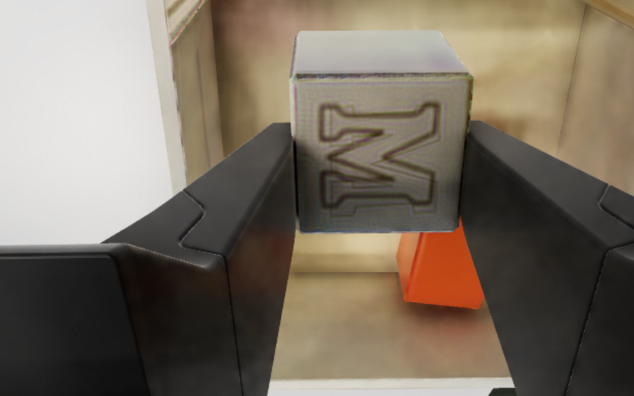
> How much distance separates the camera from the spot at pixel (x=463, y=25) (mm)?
197 mm
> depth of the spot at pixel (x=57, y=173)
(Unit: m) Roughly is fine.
0.23 m
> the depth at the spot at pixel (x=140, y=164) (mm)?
228 mm
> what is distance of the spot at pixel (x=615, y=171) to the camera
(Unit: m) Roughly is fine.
0.18 m
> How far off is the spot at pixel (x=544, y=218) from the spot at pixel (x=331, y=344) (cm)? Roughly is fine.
15 cm
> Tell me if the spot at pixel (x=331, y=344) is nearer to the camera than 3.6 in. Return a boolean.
false
